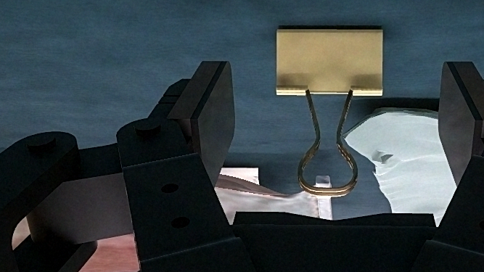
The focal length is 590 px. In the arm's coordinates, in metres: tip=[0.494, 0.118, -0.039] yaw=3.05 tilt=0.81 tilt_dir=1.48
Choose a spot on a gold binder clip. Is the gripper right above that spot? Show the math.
Gold binder clip: at (358, 62)
Going straight down, the gripper lands at: (336, 3)
Gap right in the picture ≈ 0.007 m
Gap up in the picture ≈ -0.016 m
Picture right, in the arm's axes = (cos(yaw), sin(yaw)) = (cos(3.05), sin(3.05)) = (-0.996, 0.091)
Picture up, in the arm's axes = (-sin(yaw), cos(yaw)) = (-0.091, -0.996)
Move = gap right × picture right + gap up × picture up = 0.007 × (-0.996, 0.091) + (-0.016) × (-0.091, -0.996) = (-0.006, 0.017) m
Goal = tip + move = (0.494, 0.118) + (-0.006, 0.017) = (0.488, 0.135) m
Length of the move = √((-0.006)² + 0.017²) = 0.018 m
Lined up (within 0.02 m)? 0.018 < 0.02, so yes
